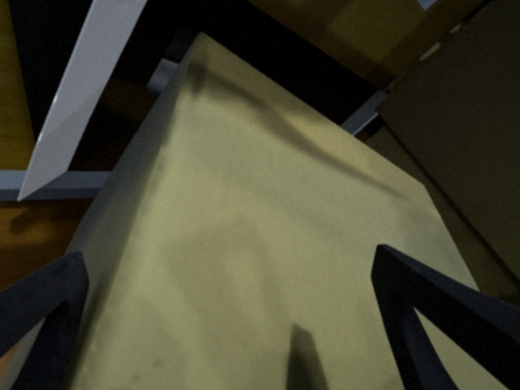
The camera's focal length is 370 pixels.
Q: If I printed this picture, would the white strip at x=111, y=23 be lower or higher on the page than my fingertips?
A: The white strip at x=111, y=23 is higher in the picture.
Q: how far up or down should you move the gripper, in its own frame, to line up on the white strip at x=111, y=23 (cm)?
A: 5.1 cm up.
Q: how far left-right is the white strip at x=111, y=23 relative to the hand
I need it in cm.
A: About 8.4 cm to the left, I think.
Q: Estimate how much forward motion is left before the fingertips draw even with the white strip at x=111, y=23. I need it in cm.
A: Approx. 19.9 cm.
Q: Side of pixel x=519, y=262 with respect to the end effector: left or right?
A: Right for pixel x=519, y=262.
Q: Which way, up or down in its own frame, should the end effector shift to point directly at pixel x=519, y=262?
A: Move down.
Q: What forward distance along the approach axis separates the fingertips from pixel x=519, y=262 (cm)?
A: Approximately 16.5 cm.
